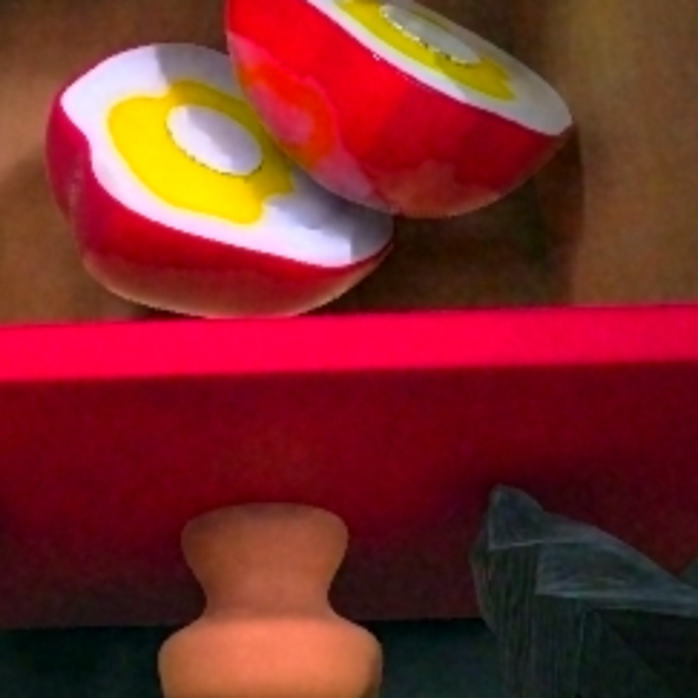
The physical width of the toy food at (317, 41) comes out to 4.9 cm.
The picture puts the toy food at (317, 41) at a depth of 17.3 cm.
